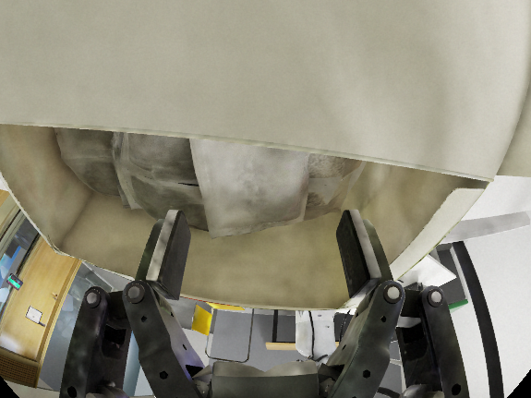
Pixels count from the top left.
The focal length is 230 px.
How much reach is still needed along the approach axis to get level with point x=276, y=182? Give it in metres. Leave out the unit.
0.011
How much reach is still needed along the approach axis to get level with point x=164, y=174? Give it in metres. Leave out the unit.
0.027
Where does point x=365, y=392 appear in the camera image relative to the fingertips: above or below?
below
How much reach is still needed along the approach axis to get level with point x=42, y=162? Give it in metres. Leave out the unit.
0.019
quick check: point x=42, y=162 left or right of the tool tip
left
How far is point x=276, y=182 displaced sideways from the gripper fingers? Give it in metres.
right by 0.006
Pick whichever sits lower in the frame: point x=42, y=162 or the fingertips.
the fingertips
